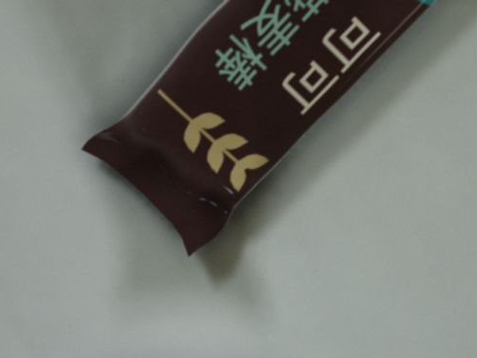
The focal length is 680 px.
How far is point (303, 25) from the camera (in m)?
0.145
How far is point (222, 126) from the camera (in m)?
0.153
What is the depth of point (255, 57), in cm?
14.8
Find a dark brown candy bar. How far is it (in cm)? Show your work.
Position in the image: (259, 69)
Opposite edges: (202, 22), (310, 127)
Size in pixels = sqrt((310 - 202)^2 + (127 - 22)^2) = 151 px
Real size: about 3.4 cm
Distance from the camera = focal length * real size / size in pixels = 680 * 3.4 / 151 = 15.3 cm
